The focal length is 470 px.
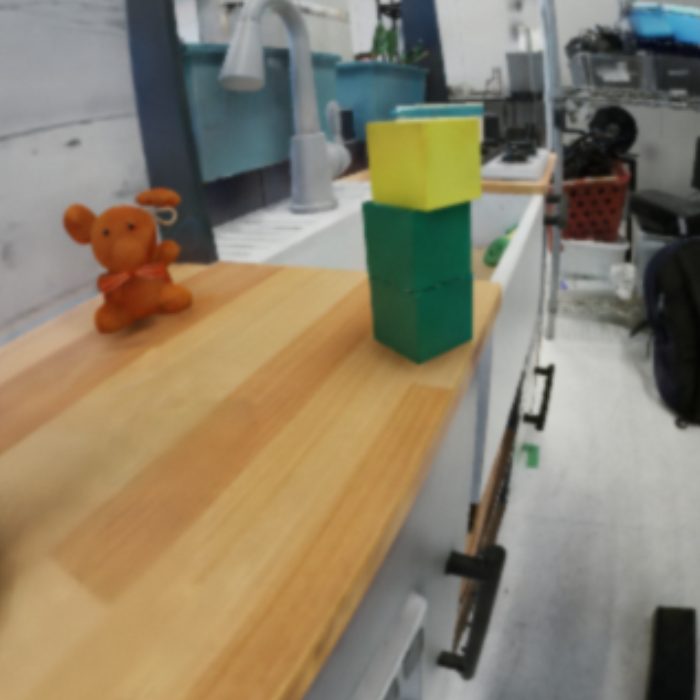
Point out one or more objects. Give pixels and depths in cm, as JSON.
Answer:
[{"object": "yellow block", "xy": [444, 171], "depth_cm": 14.4}, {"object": "faucet", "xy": [246, 36], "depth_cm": 30.1}, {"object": "orange plush animal", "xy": [124, 241], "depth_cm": 20.5}, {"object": "green block", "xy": [405, 334], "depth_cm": 17.5}]

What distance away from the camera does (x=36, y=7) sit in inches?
7.43

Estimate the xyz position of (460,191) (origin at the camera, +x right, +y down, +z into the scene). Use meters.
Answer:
(0.038, -0.054, 0.151)

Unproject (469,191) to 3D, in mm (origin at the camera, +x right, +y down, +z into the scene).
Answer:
(42, -55, 154)

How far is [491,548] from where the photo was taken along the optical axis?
258mm

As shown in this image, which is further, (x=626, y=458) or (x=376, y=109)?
(x=626, y=458)

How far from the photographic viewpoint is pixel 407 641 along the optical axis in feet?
0.593

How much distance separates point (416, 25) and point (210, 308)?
780 mm

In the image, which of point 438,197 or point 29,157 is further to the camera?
point 29,157

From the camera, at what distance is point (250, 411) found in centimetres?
16.0

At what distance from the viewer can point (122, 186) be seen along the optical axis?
0.290m

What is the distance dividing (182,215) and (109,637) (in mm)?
285

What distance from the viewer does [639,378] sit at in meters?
1.065

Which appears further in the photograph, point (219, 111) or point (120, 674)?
point (219, 111)

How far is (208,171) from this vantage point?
357mm

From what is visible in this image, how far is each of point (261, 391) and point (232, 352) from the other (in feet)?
0.123

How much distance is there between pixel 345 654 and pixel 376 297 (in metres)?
0.133

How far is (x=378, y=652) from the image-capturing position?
175mm
